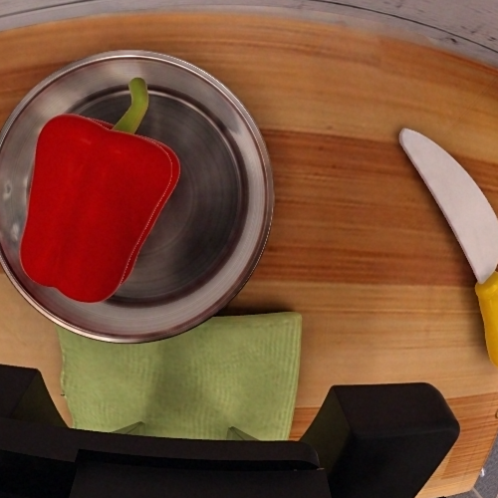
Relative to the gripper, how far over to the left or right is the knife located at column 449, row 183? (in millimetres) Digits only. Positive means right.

111

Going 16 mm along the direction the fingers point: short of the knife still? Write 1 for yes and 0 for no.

1

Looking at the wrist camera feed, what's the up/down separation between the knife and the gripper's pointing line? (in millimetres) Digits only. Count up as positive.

105

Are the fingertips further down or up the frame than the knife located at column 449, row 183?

down

